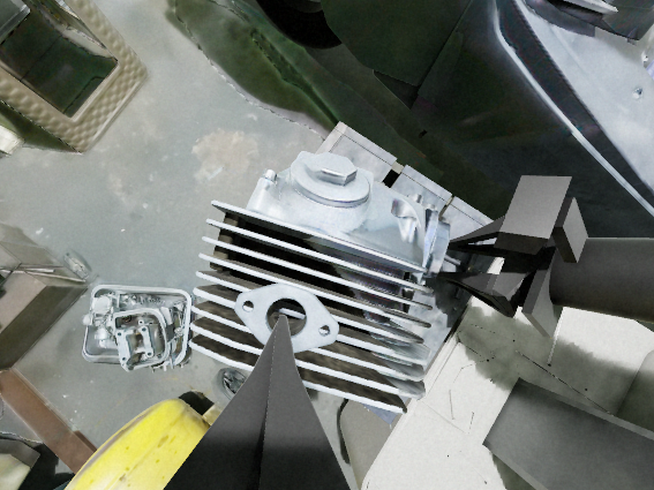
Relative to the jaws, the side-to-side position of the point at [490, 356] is 31.9 centimeters to the right.
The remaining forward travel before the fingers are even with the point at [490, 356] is 11.7 centimeters.
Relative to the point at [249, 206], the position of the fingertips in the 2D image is lower.
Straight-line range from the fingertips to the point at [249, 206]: 7.2 centimeters.
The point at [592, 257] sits 22.3 centimeters from the gripper's fingertips.
